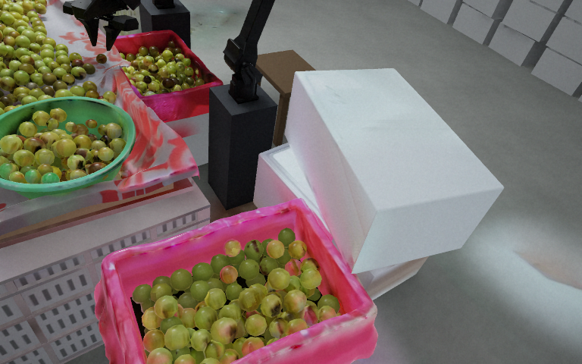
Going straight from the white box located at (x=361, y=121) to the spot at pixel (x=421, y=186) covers 18.5 centimetres.
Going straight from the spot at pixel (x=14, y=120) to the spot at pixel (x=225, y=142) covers 49.8 centimetres.
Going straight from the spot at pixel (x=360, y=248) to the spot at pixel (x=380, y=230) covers 5.3 centimetres.
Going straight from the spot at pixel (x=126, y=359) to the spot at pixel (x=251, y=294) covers 22.5 centimetres.
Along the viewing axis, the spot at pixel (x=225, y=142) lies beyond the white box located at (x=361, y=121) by 35.2 centimetres.
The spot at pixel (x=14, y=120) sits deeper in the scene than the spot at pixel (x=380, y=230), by 13.1 centimetres.
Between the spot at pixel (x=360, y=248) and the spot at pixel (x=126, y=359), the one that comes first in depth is the spot at pixel (x=126, y=359).
